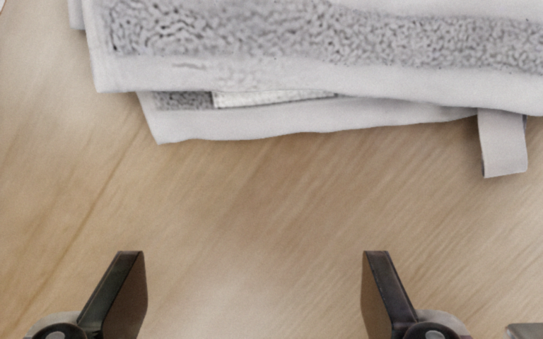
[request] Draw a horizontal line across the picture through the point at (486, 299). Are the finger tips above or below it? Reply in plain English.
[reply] The finger tips appear above the point at (486, 299) in the picture.
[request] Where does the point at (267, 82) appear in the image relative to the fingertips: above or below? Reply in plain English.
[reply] The point at (267, 82) appears above the fingertips in the image.
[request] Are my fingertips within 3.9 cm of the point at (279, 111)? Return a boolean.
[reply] false
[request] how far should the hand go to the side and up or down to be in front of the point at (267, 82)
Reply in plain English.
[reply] The end effector points straight at the point at (267, 82) after shifting 0 cm right and 6 cm up.
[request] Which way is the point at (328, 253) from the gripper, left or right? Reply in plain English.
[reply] The lateral correction needed for the point at (328, 253) is to the right.
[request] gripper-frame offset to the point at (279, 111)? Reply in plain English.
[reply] In the end effector's own frame, reaching the point at (279, 111) takes a move of 1 cm right, 4 cm up and 4 cm forward.
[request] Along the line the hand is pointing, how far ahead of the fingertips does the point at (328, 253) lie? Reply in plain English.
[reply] In the gripper's forward direction, the gap from the tips to the point at (328, 253) measures 4 cm.
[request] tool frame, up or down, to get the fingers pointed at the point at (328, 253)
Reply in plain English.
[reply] In the gripper's frame, pointing straight at the point at (328, 253) requires the gripper to move down.
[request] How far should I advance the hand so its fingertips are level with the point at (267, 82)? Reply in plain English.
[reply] To be level with the point at (267, 82), the gripper must still advance 2 cm.
